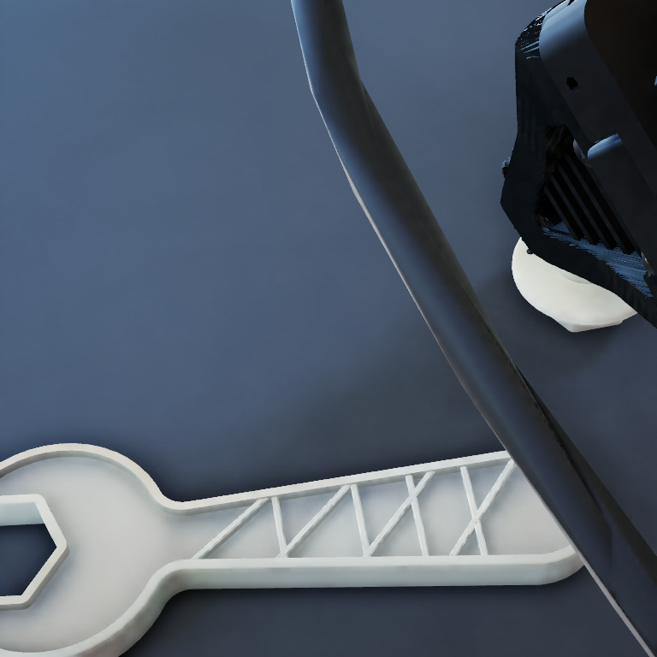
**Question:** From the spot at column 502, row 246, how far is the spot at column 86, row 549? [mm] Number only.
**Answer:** 124

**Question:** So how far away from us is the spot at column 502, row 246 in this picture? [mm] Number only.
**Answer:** 329

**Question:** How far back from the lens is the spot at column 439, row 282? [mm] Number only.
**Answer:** 148

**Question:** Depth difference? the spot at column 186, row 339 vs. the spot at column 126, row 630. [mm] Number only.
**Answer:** 55

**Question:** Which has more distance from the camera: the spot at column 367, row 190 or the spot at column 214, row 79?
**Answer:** spot at column 214, row 79

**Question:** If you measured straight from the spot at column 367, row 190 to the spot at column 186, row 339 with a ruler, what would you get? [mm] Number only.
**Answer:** 168

